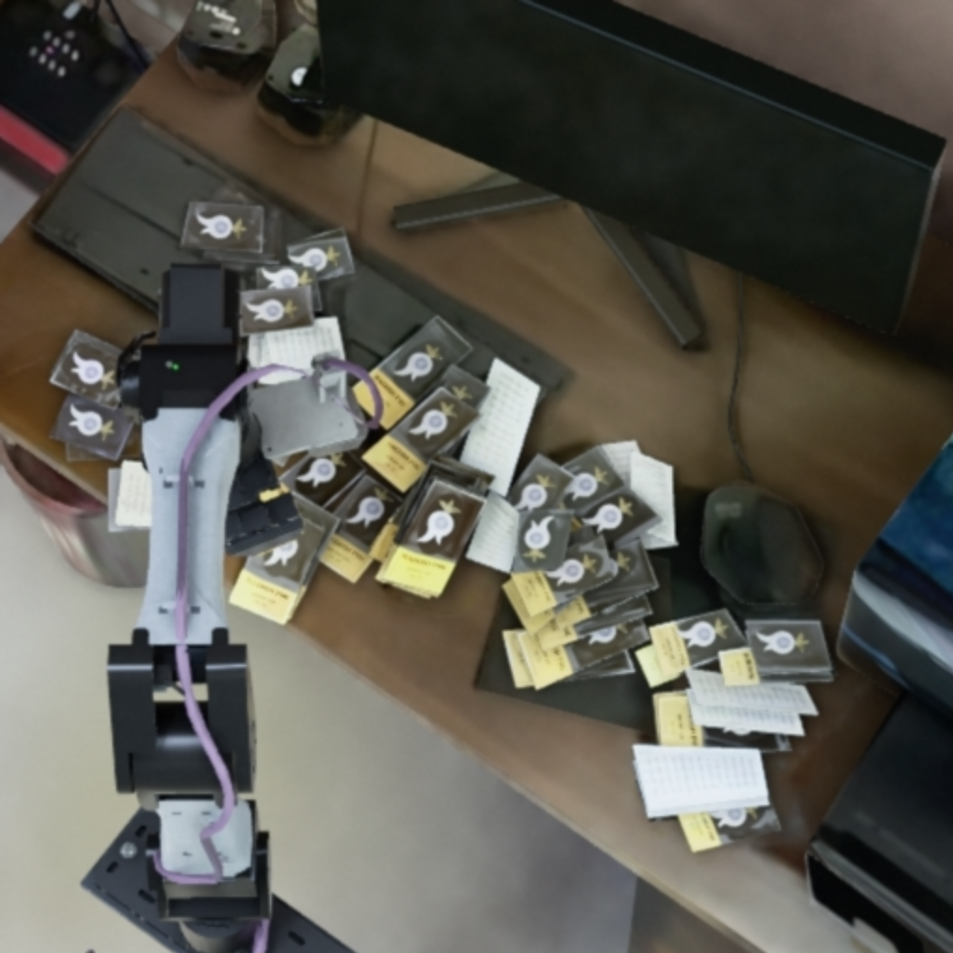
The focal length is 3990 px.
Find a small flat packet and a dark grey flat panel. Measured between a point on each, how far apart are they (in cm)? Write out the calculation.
Small flat packet: at (701, 837), depth ≈ 303.9 cm
Dark grey flat panel: at (94, 205), depth ≈ 318.8 cm
Gap in the image plane ≈ 69.1 cm
Depth gap = 318.8 - 303.9 = 14.9 cm
Distance = √(gap in the image plane² + depth gap²) = √(69.1² + 14.9²) = 70.7 cm
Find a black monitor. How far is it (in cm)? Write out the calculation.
Location: (551, 96)
Edges: (318, 39), (913, 282)
Apparent size = √((913 - 318)² + (282 - 39)²) = 643 px
Real size ≈ 49.2 cm
Distance = focal length · real size / apparent size = 3990 · 49.2 / 643 = 305.3 cm
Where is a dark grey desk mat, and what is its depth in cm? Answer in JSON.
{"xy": [613, 697], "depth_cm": 307.9}
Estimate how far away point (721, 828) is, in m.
3.042
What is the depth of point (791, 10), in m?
3.190
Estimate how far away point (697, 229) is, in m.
3.068
